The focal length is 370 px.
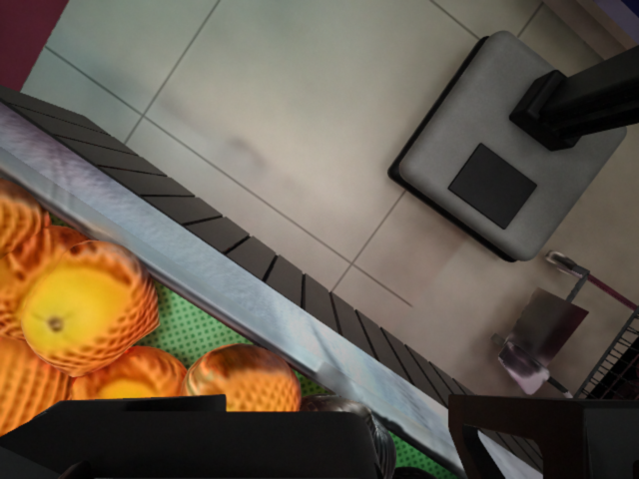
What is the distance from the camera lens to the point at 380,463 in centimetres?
28.1

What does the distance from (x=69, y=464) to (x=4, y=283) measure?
9.90 inches

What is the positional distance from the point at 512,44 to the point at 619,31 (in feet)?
1.06

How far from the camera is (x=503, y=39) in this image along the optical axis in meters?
0.98

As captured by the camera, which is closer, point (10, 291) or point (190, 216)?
point (10, 291)

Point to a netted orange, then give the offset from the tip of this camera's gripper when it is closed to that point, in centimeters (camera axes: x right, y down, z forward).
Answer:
(94, 289), offset (-16.3, -3.5, 10.8)

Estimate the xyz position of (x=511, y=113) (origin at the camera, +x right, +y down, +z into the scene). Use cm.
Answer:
(50.7, -33.3, 98.6)

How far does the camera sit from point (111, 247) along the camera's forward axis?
10.99 inches

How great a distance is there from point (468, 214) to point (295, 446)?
1056 mm

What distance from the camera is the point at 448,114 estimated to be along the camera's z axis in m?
0.99

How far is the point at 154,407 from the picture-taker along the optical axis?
3.57 inches

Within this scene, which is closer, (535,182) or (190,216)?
(190,216)

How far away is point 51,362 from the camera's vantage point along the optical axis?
257 millimetres

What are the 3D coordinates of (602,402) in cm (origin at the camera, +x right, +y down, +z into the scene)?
(6.1, 3.5, 8.1)

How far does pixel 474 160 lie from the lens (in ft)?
3.28

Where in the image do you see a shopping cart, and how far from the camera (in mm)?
(529, 347), 1125 mm

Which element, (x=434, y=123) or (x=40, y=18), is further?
(x=40, y=18)

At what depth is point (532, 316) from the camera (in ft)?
3.68

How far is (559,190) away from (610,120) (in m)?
0.28
